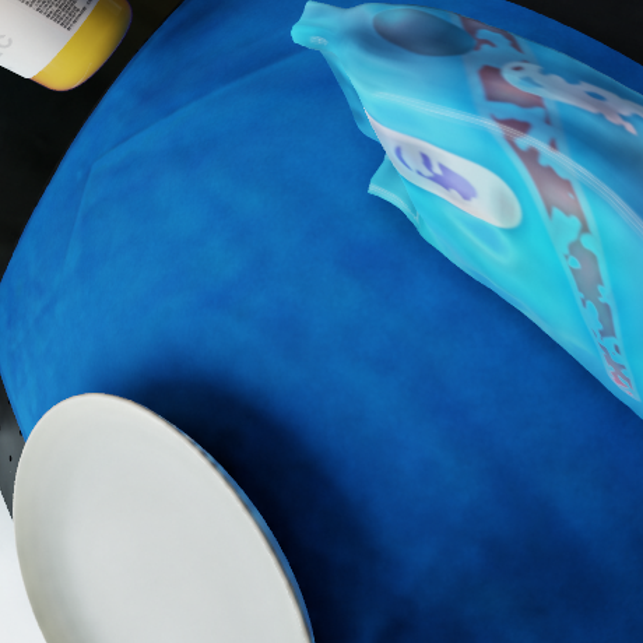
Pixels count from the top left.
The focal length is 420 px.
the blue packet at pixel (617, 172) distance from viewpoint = 4.6 centimetres
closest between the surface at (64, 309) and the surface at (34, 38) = the surface at (34, 38)
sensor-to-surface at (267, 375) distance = 14.9 centimetres
